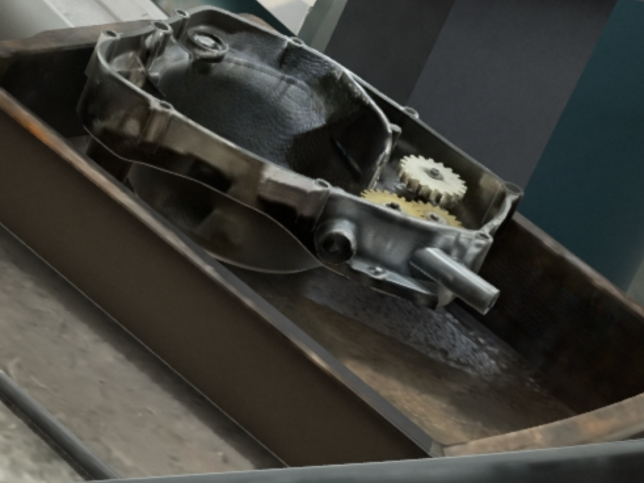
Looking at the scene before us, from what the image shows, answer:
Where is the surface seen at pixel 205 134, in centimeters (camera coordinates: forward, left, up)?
(193.4, 6.4, 5.9)

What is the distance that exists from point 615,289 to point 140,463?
0.355m

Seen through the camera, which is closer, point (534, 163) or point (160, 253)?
point (160, 253)

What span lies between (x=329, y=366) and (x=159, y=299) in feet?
0.405

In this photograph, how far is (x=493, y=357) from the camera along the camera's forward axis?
203.9cm

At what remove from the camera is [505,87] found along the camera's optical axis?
101.81 inches

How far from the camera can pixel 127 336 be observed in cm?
190.0

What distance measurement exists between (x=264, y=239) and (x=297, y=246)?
0.069 ft

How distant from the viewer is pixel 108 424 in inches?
71.30

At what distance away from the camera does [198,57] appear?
206.0 cm

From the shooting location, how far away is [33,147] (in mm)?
1917

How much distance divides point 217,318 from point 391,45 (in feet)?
2.501

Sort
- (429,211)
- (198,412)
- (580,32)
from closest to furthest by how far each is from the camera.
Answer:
(198,412)
(429,211)
(580,32)

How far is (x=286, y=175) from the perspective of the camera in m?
1.932

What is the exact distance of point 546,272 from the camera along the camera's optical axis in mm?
2032

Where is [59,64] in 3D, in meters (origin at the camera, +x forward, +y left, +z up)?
(2.006, 0.149, 0.100)

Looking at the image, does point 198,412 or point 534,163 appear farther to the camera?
point 534,163

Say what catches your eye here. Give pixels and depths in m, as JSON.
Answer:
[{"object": "long thin knife", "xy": [93, 462], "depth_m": 1.754}, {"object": "silver engine casing", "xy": [316, 167], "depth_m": 2.096}]
